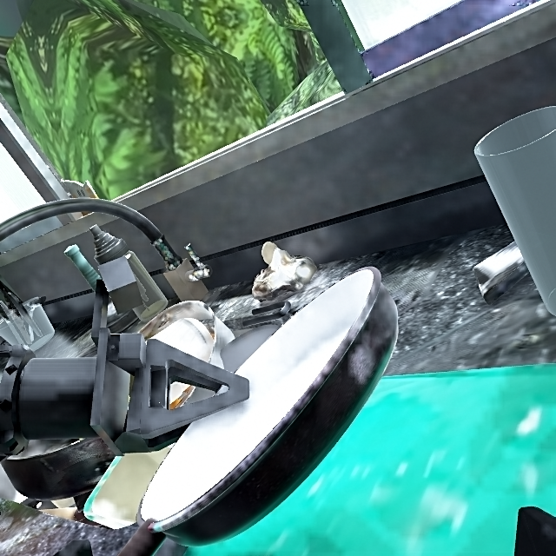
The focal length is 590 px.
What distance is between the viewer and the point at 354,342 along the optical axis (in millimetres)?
277

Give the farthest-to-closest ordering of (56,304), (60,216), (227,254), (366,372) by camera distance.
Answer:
(56,304), (60,216), (227,254), (366,372)

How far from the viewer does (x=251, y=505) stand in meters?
0.26

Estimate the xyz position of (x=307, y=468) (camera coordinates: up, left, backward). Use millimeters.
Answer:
(-86, -14, -264)

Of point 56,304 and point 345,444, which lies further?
point 56,304

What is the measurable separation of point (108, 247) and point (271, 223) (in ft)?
0.97

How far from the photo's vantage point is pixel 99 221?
106.6 cm

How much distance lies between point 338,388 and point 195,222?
69.4 cm

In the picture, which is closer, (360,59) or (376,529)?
(376,529)

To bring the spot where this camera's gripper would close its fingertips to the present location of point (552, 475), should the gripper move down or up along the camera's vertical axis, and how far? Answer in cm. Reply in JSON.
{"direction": "down", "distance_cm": 6.3}

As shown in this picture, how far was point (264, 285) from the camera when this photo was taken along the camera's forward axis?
77.6 centimetres

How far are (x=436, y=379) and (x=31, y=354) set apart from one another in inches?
12.06

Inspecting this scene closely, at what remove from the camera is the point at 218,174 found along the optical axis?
2.746 ft

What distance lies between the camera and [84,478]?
2.121 feet

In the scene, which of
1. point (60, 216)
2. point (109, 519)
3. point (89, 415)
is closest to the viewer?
point (89, 415)

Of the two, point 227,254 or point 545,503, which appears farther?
point 227,254

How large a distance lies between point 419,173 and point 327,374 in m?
0.46

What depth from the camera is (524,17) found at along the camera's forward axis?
52.3 centimetres

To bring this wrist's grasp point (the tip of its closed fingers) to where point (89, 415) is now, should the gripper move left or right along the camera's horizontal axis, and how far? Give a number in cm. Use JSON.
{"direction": "left", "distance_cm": 13.1}

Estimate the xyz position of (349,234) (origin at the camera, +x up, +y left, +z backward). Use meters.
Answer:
(0.055, -0.092, -0.749)

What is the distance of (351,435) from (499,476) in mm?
129

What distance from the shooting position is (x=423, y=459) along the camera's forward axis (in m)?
0.40

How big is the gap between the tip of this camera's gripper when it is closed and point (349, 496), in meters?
0.32

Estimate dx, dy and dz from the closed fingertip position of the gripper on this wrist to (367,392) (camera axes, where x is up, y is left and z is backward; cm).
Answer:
(-0.5, -3.8, -17.3)

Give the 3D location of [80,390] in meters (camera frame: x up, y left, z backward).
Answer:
(-0.076, 0.133, -0.395)

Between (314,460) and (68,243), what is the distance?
1.02m

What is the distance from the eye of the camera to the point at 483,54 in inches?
21.98
